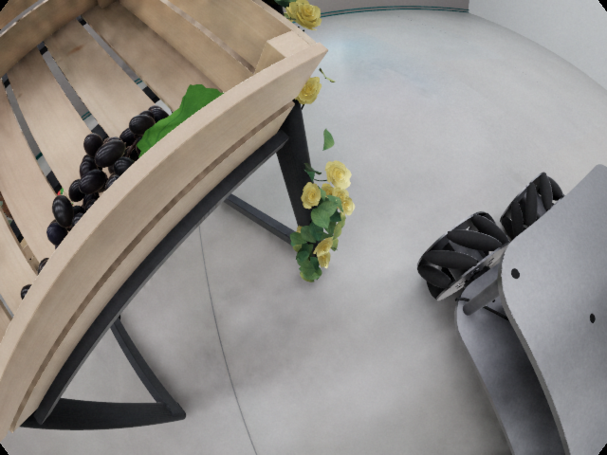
The depth of pixel (504, 105) minus the depth of the yellow rose garland at (340, 172) comes out to 52 cm.
The distance between the lens and pixel (215, 147) is 15 cm.
Checking pixel (448, 245) against pixel (531, 138), the farther from the camera turns out to be pixel (531, 138).
Looking through the camera, pixel (169, 35) is about 22 cm away.
